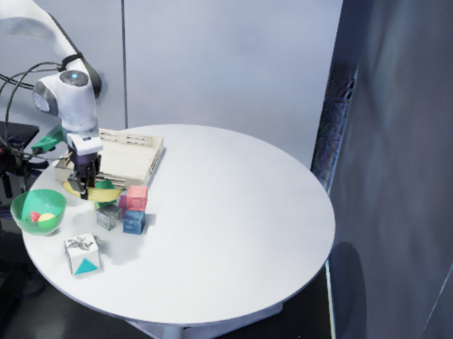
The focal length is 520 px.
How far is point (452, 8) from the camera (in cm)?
129.0
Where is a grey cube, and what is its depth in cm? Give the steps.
Pixel: (103, 217)
Edge pixels: (109, 204), (109, 231)
Apparent span = 231 − 204 = 27 px
Real span ≈ 7.8 cm
Distance from the camera = focal length × real span / apparent span = 520 × 7.8 / 27 = 150.2 cm
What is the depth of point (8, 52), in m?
2.523
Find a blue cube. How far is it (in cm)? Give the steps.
Pixel: (137, 224)
Edge pixels: (133, 210), (133, 233)
Apparent span = 233 − 210 = 23 px
Real span ≈ 6.8 cm
Distance from the camera = focal length × real span / apparent span = 520 × 6.8 / 23 = 153.7 cm
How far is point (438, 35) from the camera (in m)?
1.370
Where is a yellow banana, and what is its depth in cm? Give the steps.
Pixel: (104, 194)
Edge pixels: (88, 194), (120, 195)
Apparent span = √((120 − 88)² + (195 − 194)²) = 32 px
Real span ≈ 8.5 cm
Distance from the camera = focal length × real span / apparent span = 520 × 8.5 / 32 = 138.1 cm
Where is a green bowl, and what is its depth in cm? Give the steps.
Pixel: (48, 204)
Edge pixels: (10, 212), (64, 212)
Apparent span = 64 − 10 = 54 px
Real span ≈ 15.3 cm
Distance from the camera = focal length × real span / apparent span = 520 × 15.3 / 54 = 147.3 cm
